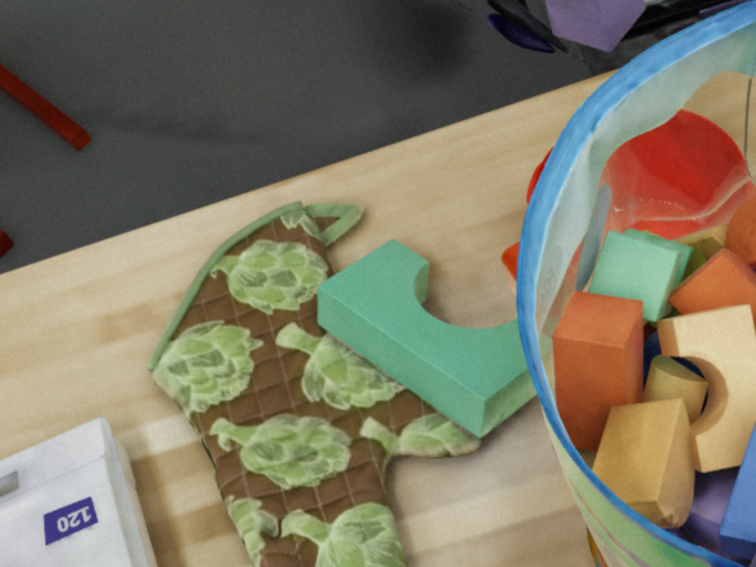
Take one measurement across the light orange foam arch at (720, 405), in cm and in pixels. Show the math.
True size: about 7.6 cm
Edge pixels: (702, 311), (733, 467)
Size in the image = sqrt((733 - 702)^2 + (467 - 311)^2) = 159 px
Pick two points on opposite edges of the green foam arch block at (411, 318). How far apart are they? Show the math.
True size: about 15.7 cm
Edge pixels: (342, 270), (529, 400)
Size in the image = sqrt((529 - 342)^2 + (400 - 270)^2) = 228 px
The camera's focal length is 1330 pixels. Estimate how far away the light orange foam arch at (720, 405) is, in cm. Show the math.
Depth = focal length * true size / size in the image = 1330 * 7.6 / 159 = 63.6 cm
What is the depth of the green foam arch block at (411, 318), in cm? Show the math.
Depth = focal length * true size / size in the image = 1330 * 15.7 / 228 = 91.6 cm
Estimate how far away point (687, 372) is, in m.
0.67
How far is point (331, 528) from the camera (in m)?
0.83
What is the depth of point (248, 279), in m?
0.96
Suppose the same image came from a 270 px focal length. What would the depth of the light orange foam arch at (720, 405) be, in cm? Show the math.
Depth = focal length * true size / size in the image = 270 * 7.6 / 159 = 12.9 cm
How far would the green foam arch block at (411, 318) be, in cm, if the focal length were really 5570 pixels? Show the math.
Depth = focal length * true size / size in the image = 5570 * 15.7 / 228 = 383.5 cm
